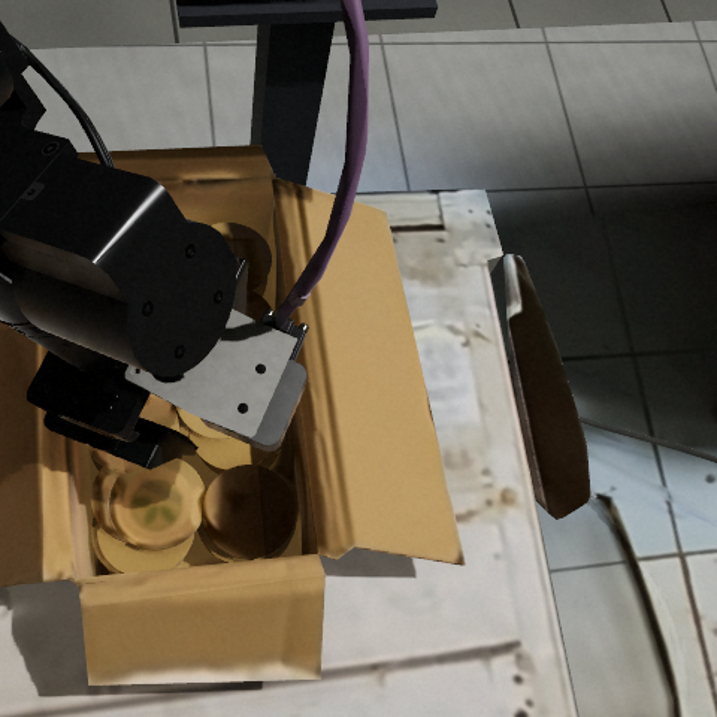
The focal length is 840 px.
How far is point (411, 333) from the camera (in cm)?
53.6
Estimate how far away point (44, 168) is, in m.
0.291
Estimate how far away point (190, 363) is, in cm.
31.1
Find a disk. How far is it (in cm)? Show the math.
Position in the image: (102, 501)
Edge pixels: (103, 466), (110, 535)
Apparent span = sqrt((110 - 103)**2 + (535 - 466)**2) = 69 px
Physical span ~ 4.1 cm
Distance from the camera = focal length * physical span / apparent span = 840 * 4.1 / 69 = 49.9 cm
